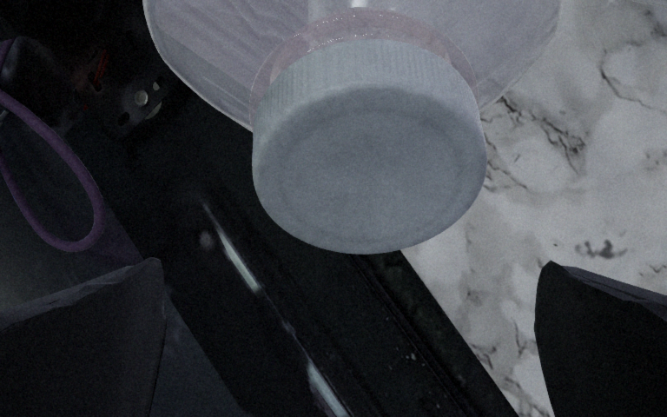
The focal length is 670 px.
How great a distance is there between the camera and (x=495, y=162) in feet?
1.247

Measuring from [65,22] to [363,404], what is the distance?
304mm

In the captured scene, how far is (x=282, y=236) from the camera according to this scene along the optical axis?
1.407 ft

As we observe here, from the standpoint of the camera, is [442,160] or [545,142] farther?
[545,142]

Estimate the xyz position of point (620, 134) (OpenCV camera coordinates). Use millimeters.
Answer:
(151, -39, 355)

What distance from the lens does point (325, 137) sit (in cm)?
10.6

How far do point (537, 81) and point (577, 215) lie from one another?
0.251 feet

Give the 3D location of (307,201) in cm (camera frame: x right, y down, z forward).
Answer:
(-0.5, -0.1, 11.6)

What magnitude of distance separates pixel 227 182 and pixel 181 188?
36 mm

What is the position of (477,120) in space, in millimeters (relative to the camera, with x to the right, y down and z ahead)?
(23, -14, 108)

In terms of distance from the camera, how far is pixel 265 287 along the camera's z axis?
435 millimetres

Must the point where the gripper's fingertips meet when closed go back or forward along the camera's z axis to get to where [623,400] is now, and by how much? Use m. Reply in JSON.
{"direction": "back", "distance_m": 0.026}

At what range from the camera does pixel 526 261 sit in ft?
1.231

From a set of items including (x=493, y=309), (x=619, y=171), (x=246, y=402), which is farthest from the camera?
(x=246, y=402)

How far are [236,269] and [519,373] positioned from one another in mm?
187

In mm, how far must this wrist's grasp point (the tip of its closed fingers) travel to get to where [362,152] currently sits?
16

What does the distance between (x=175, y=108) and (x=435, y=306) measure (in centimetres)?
21.7

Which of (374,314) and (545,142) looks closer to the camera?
(545,142)

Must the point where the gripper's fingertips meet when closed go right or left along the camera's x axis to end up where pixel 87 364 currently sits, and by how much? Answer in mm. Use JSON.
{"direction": "left", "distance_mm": 31}

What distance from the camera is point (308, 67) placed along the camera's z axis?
0.347 ft

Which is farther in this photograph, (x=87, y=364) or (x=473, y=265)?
(x=473, y=265)

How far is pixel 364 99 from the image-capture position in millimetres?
101

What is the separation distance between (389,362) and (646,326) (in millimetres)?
340

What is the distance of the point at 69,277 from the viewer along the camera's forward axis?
0.500 meters

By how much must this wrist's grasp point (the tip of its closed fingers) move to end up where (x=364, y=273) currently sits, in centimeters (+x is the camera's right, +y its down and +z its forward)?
(1.7, 3.3, 30.9)

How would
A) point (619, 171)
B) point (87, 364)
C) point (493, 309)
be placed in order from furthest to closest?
point (493, 309) > point (619, 171) > point (87, 364)

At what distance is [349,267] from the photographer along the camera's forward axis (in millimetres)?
412
